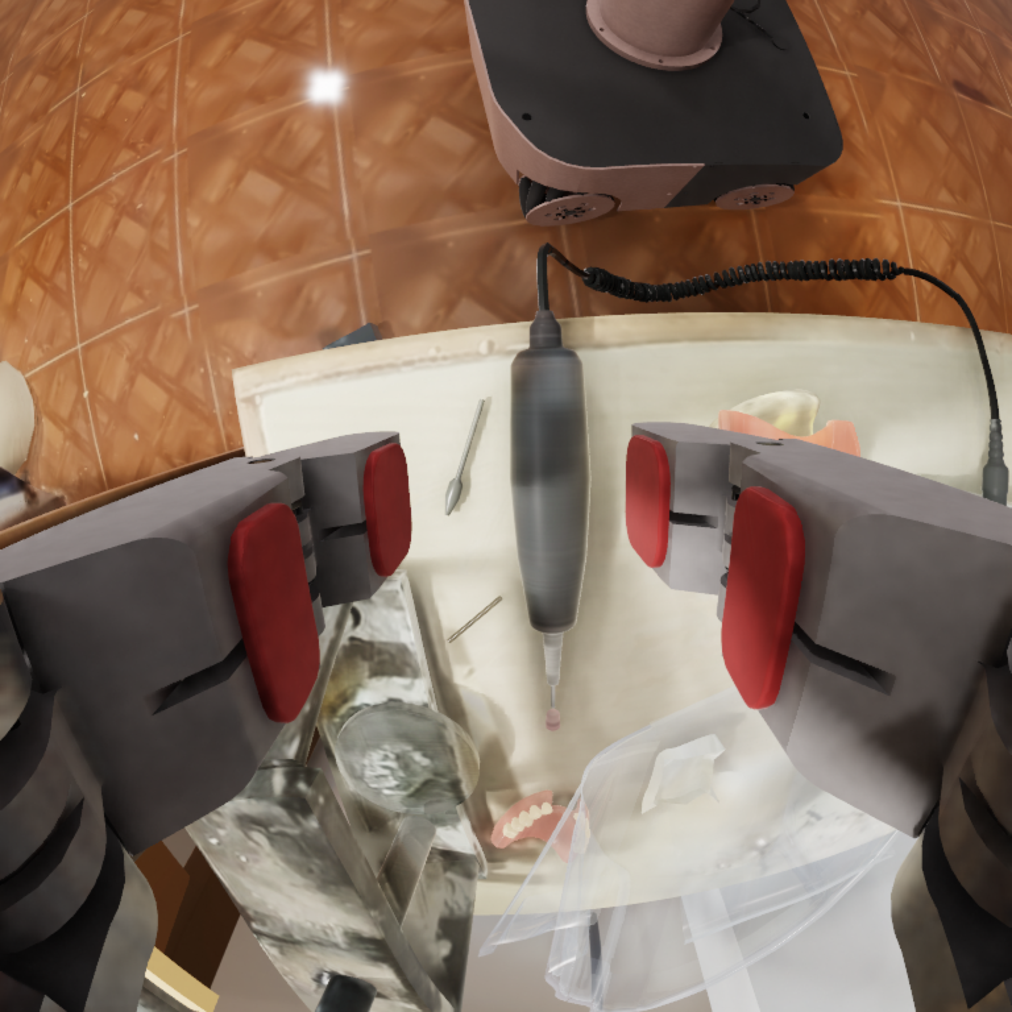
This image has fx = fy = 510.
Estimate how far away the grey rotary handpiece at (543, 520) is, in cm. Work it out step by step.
Real size: about 2.8 cm
Endpoints: (513, 520), (589, 520)
Size in pixels = 589 - 513 = 76 px
Depth = focal length * real size / size in pixels = 510 * 2.8 / 76 = 18.8 cm
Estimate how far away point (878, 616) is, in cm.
4.4
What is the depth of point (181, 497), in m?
0.06
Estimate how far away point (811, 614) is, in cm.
5.3
